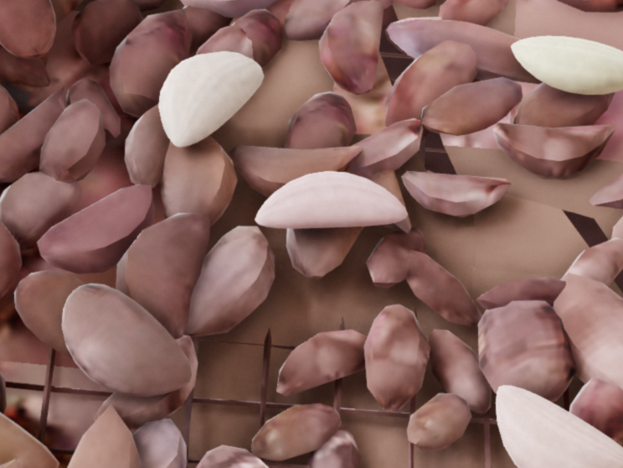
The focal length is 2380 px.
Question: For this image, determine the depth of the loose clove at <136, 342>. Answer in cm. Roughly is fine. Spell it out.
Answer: Thirty-six centimetres.

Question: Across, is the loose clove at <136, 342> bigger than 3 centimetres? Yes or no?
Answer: No.

